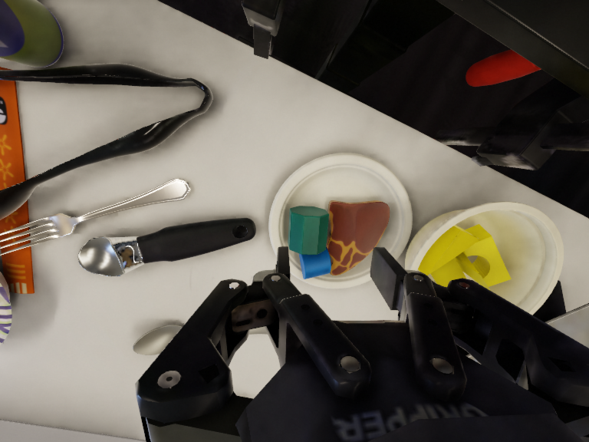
Prompt: whats closer to the camera the toy steak seen at (350, 242) or the point at (368, 35)
Tell me briefly.
Response: I'd say the toy steak seen at (350, 242).

Prompt: whats closer to the camera the green octagonal block seen at (307, 219) or the point at (231, 260)
Tell me briefly.
Response: I'd say the green octagonal block seen at (307, 219).

Prompt: whats closer to the camera the point at (455, 81) or the point at (18, 84)
Tell me briefly.
Response: I'd say the point at (18, 84).

Prompt: whats closer to the camera the point at (212, 260) or the point at (556, 166)
Tell me briefly.
Response: I'd say the point at (212, 260).

Prompt: distance camera the yellow arch block seen at (494, 272)
Report lengths in centimetres. Tell me briefly.
Response: I'd say 28cm.

Prompt: Report the depth value at the silver fork seen at (64, 226). Report lengths in centimetres. Tell me briefly.
Response: The depth is 27cm.

Prompt: From the viewpoint of this shot, is the point at (318, 4) under 41cm away? Reply YES or NO.
Response: NO

